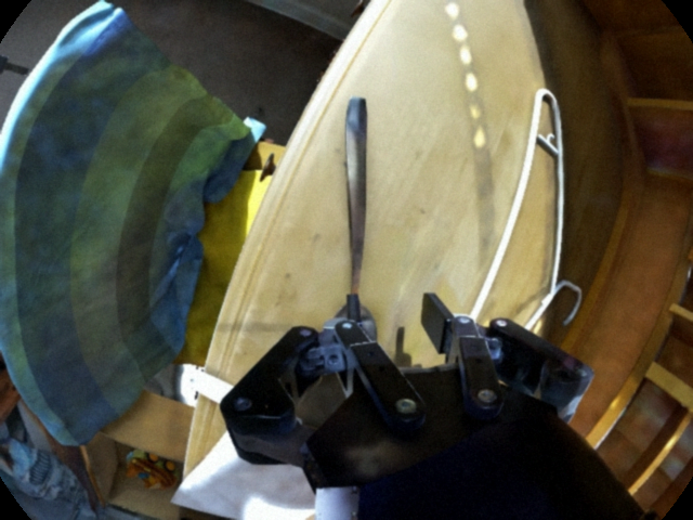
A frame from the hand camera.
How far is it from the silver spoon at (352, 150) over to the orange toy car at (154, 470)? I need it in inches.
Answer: I'd say 26.8 inches.
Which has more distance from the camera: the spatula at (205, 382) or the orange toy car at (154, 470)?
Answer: The orange toy car is deeper.
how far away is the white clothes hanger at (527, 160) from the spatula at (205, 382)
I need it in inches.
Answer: Somewhere around 13.6 inches.
